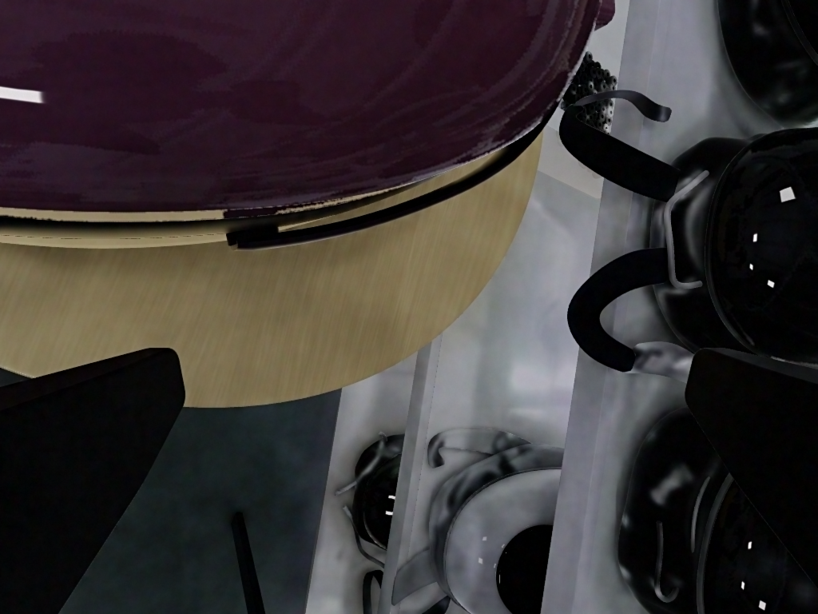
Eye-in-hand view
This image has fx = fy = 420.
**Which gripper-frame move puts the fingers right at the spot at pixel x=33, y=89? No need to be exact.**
left by 0.08 meters, up by 0.05 meters and forward by 0.02 meters

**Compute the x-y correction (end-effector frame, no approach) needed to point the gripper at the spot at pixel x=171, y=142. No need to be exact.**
left by 0.06 meters and up by 0.04 meters

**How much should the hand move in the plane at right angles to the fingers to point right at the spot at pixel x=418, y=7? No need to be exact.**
left by 0.00 meters and up by 0.07 meters

